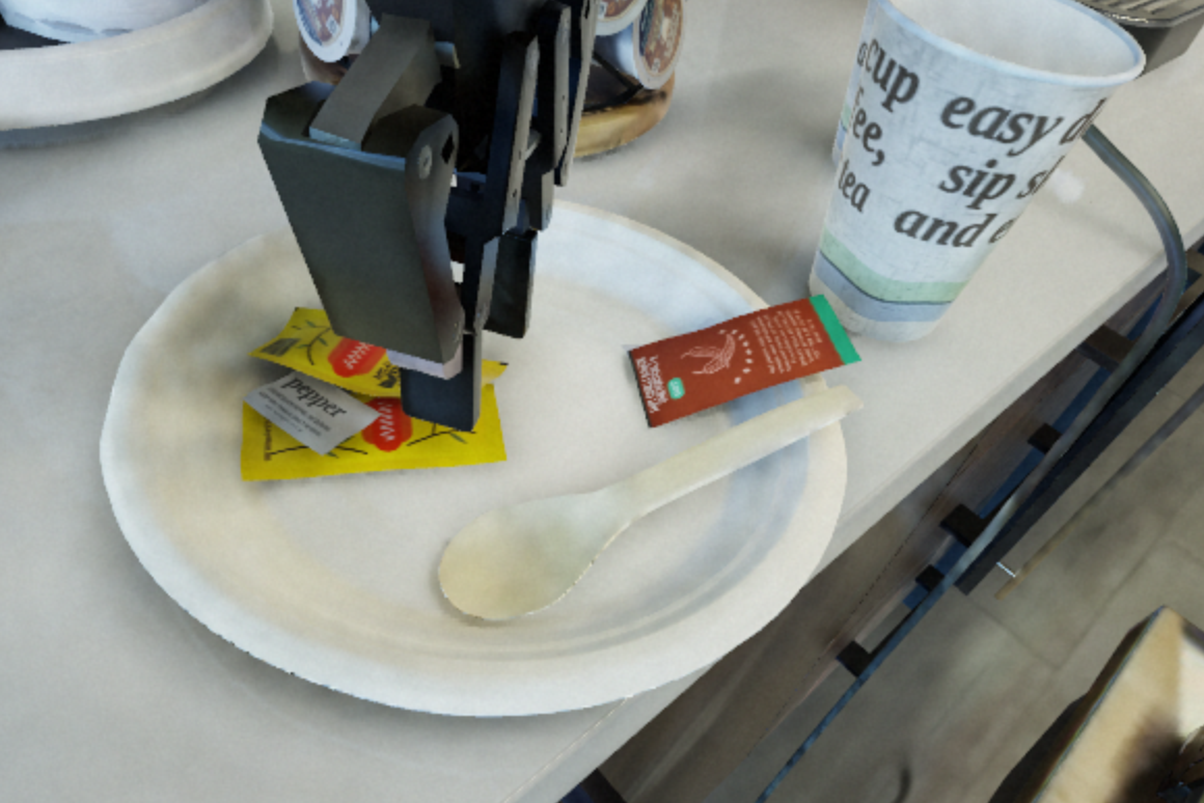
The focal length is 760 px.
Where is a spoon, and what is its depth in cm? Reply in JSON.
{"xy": [542, 550], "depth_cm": 22.4}
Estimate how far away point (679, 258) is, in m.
0.30
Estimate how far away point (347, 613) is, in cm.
19.3
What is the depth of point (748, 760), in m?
1.09
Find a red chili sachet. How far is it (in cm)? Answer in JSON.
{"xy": [735, 351], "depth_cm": 26.9}
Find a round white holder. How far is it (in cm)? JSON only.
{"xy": [98, 84], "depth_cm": 31.4}
